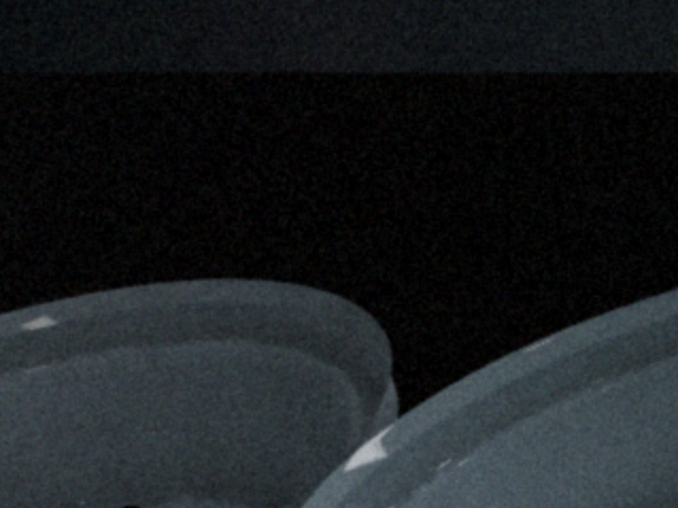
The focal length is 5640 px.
The spot at pixel (351, 319) has a depth from the camera of 0.540 meters.
The spot at pixel (621, 464) is at a depth of 0.516 meters.
The range from the camera to the spot at pixel (7, 453) is 0.564 meters.
The real-world distance between the spot at pixel (668, 485) and the spot at pixel (351, 319) is approximately 0.040 meters.
The range from the camera to the spot at pixel (313, 475) is 0.547 meters.
From the viewpoint of this photo, the spot at pixel (275, 292) is 0.551 meters away.
Measured point to point, the spot at pixel (313, 475) and the spot at pixel (145, 305) are 0.028 meters apart.
The estimated depth of the spot at pixel (668, 485) from the camera is 0.517 meters.
